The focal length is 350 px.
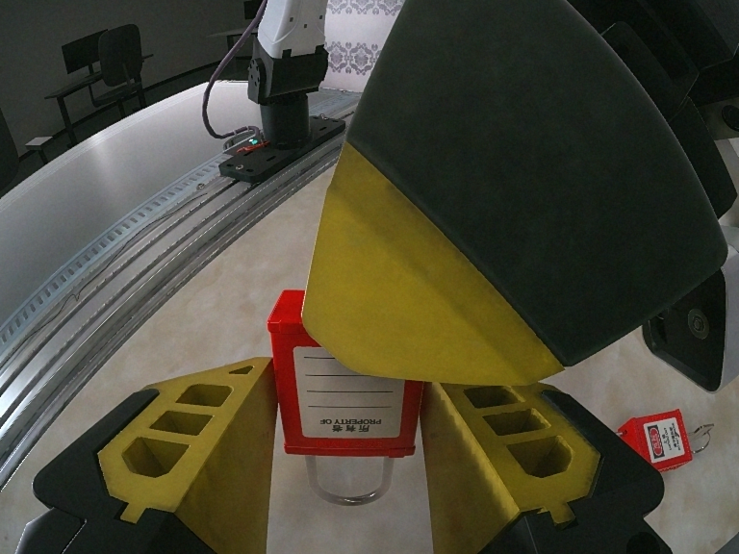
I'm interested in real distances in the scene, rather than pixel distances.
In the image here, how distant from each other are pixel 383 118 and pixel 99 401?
0.853 feet

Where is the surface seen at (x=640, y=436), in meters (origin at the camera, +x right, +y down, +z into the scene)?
(0.165, 0.097, 0.150)

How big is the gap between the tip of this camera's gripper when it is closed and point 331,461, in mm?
104

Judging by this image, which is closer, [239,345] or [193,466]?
[193,466]

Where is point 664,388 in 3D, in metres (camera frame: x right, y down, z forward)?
(0.230, 0.087, 0.191)

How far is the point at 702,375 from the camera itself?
0.216ft

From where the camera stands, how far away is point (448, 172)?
0.104 feet

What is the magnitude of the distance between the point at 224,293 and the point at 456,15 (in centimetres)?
25.9

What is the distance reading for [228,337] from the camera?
225 millimetres

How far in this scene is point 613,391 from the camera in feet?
0.636

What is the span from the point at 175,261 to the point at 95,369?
0.406 ft

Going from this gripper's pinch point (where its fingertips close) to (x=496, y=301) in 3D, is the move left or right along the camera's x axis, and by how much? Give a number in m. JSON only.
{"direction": "right", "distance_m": 0.019}

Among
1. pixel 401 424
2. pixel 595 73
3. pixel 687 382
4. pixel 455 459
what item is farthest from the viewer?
pixel 687 382

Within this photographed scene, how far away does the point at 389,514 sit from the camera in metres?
0.149

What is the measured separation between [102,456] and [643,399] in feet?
0.955

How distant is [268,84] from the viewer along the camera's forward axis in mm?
326

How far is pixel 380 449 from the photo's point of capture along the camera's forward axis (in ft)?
0.297

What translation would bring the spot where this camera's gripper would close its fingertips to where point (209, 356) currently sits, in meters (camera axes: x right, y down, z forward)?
(-0.103, 0.027, 0.116)

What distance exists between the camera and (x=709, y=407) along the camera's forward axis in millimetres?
172

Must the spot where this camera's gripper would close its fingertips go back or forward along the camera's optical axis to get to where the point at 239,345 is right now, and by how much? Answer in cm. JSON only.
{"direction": "forward", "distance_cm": 12.3}

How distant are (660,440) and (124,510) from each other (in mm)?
251

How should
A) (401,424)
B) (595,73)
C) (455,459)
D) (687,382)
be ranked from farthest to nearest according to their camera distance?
(687,382) > (401,424) > (455,459) > (595,73)

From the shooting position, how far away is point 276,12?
0.258m

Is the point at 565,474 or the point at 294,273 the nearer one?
the point at 565,474

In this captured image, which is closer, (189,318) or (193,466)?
(193,466)

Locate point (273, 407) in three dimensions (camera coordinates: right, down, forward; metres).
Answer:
(-0.026, 0.036, 0.088)
